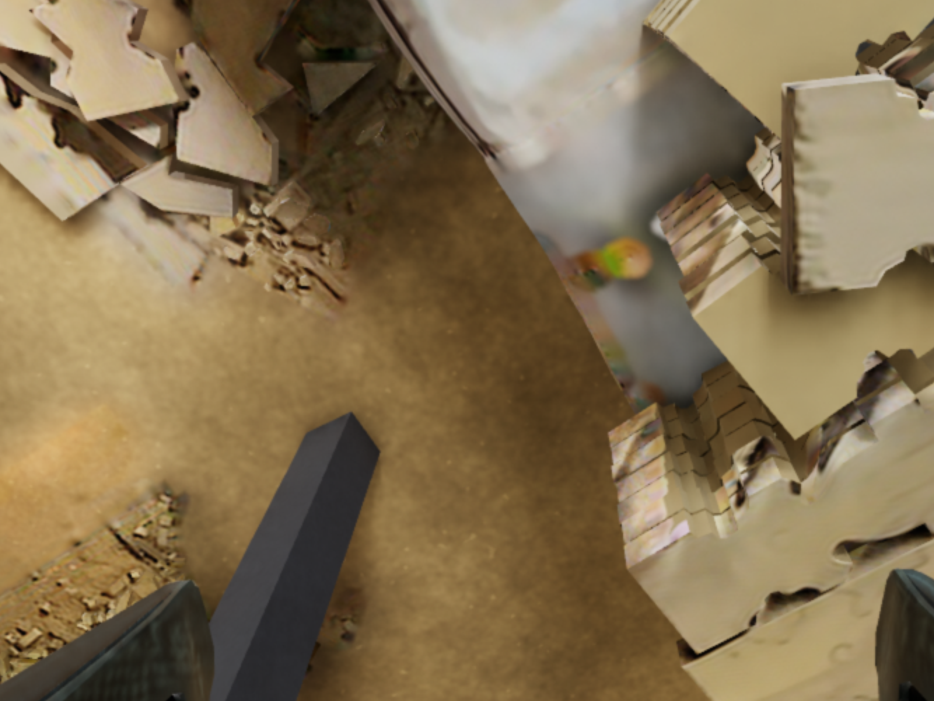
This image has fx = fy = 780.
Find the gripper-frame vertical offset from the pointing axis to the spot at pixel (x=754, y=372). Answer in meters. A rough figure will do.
down: 0.06
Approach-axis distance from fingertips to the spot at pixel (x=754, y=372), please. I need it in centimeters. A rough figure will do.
17
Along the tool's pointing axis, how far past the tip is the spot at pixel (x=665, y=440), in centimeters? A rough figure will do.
24
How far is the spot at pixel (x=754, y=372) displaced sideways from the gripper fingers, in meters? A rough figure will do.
right: 0.07
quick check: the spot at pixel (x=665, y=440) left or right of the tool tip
right
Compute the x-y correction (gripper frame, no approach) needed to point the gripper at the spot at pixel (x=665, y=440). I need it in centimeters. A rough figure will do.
right: 6; down: 13
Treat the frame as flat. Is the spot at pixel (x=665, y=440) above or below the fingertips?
above
